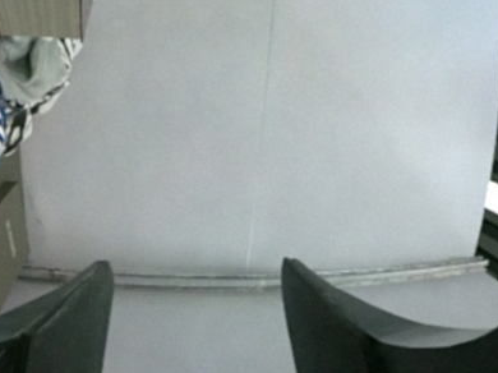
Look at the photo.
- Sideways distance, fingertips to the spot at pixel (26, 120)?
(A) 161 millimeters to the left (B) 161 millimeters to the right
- A
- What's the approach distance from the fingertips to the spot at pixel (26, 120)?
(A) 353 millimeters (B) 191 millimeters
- B
